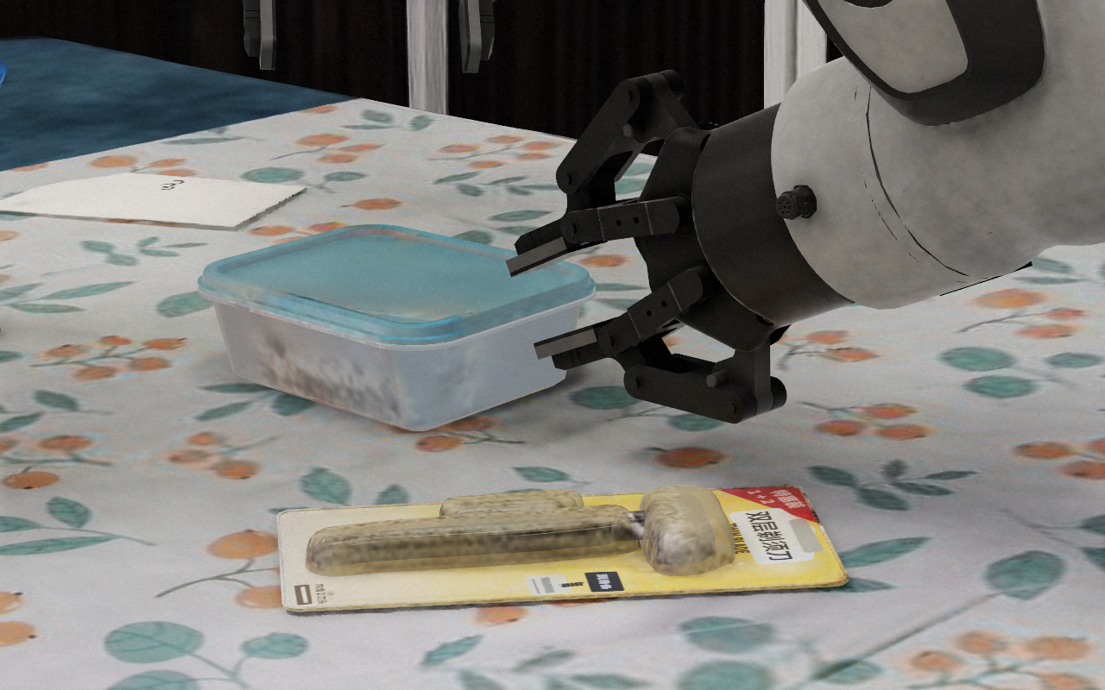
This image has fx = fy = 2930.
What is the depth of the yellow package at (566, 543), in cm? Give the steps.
Real size ≈ 19.6 cm
Edges: (278, 557), (826, 531)
Size in pixels = √((826 − 278)² + (557 − 531)²) = 549 px
Distance = focal length × real size / size in pixels = 2930 × 19.6 / 549 = 104.6 cm
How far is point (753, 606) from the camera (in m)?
0.993
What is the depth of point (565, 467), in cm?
112.9
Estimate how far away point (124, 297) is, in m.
1.363
